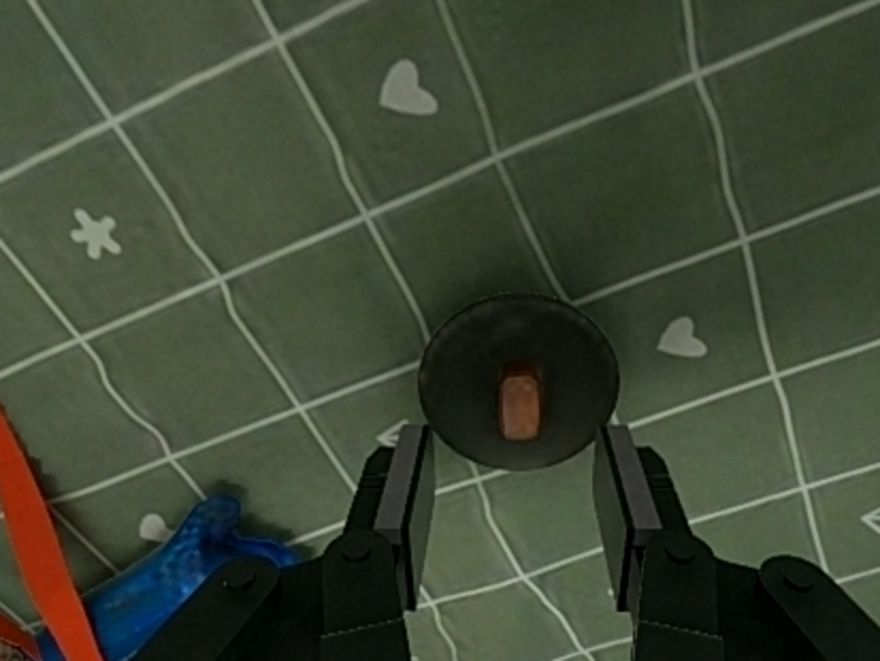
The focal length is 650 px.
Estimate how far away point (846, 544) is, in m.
0.237
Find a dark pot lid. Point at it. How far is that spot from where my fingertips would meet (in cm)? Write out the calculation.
Where the fingertips would meet: at (514, 470), depth ≈ 15.4 cm
Dark pot lid: at (482, 397), depth ≈ 18.9 cm
Ahead = object depth − fingertip depth = 18.9 − 15.4 = 3.5 cm
Right of the fingertips ≈ -0.9 cm
Down from the fingertips ≈ -1.5 cm
Total distance = √(ahead² + right² + down²) = √(3.5² + (-0.9)² + (-1.5)²) = 3.9 cm
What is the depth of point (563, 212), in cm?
18.1
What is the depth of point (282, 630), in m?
0.108
